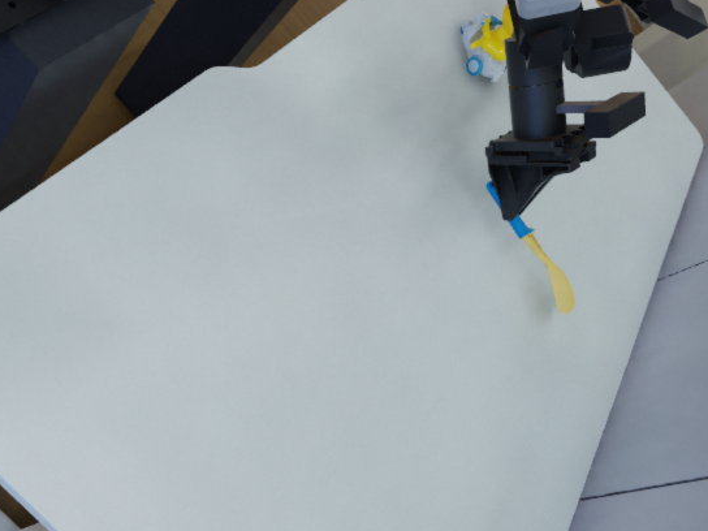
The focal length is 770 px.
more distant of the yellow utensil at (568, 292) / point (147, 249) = The yellow utensil at (568, 292).
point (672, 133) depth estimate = 131 cm.
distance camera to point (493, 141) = 83 cm.
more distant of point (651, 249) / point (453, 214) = Point (651, 249).
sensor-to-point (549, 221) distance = 99 cm.
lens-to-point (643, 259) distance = 110 cm.
